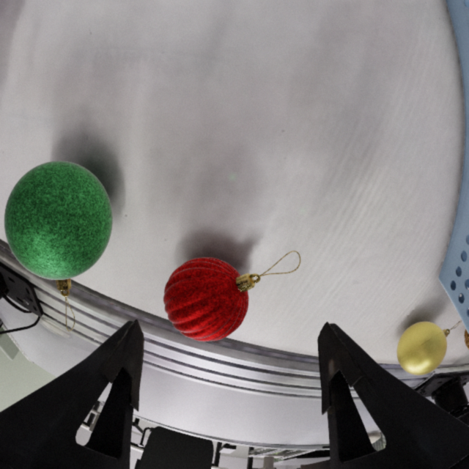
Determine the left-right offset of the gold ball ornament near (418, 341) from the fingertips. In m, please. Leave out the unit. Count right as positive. 0.176
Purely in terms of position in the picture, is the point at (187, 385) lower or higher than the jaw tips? lower
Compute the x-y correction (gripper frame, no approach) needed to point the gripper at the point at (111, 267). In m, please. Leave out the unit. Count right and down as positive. (-0.111, 0.038)
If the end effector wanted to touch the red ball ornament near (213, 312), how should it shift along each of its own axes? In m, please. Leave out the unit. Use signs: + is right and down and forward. (-0.011, 0.017, 0.029)
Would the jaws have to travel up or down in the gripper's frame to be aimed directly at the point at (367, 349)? down
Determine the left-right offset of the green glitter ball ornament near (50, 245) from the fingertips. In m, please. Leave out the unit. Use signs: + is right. -0.095
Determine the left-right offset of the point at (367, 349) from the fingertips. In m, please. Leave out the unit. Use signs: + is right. 0.152
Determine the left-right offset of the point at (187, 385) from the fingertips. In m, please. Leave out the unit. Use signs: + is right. -0.072
